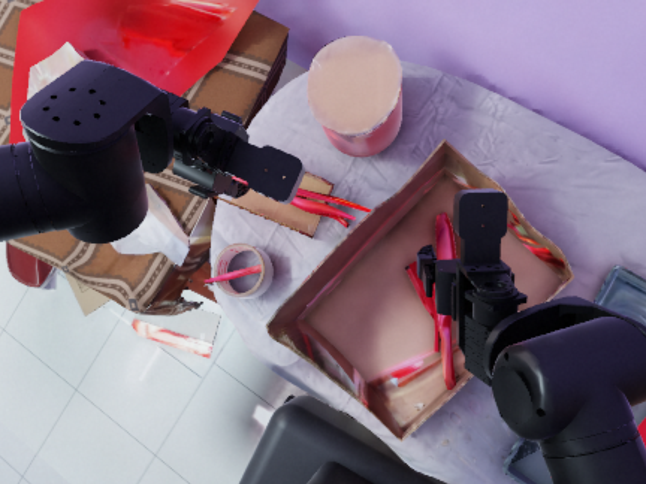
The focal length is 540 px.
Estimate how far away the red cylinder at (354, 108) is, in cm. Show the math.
Real span ≈ 17.2 cm
Opposite edges: (354, 35), (354, 156)
Apparent span = 156 - 35 = 121 px
Distance from the camera = focal length × real span / apparent span = 540 × 17.2 / 121 = 76.8 cm
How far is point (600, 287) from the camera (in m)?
0.76
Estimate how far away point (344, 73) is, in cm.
74.7
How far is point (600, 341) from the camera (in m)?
0.43
